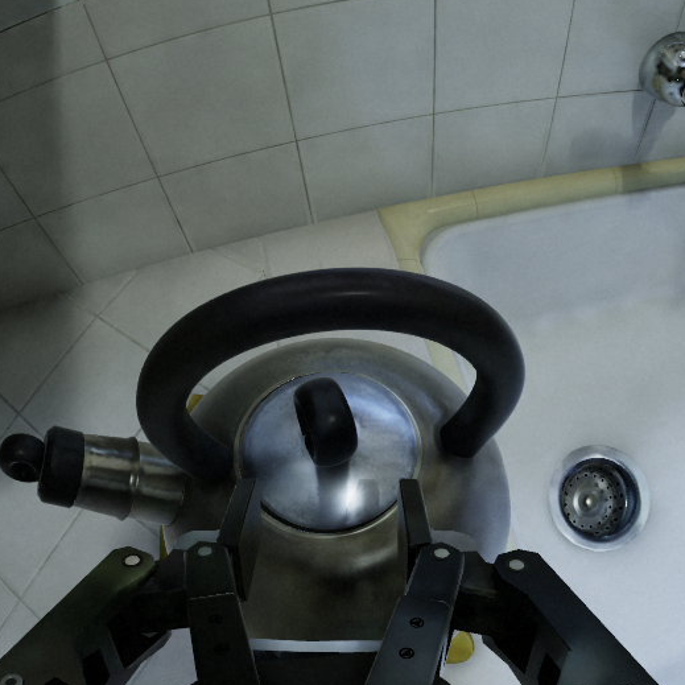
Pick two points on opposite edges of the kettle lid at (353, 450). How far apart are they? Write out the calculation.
Actual span ≈ 7.3 cm
Edge pixels: (242, 450), (416, 450)
Span in pixels = 416 - 242 = 174 px
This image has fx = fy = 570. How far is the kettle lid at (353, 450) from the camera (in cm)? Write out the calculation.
Depth = focal length × actual span / span in pixels = 570 × 7.3 / 174 = 23.9 cm
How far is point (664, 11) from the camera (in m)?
0.349
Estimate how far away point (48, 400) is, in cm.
42.4
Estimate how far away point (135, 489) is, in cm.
22.9
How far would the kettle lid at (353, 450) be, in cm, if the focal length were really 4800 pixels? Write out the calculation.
Depth = focal length × actual span / span in pixels = 4800 × 7.3 / 174 = 201.4 cm
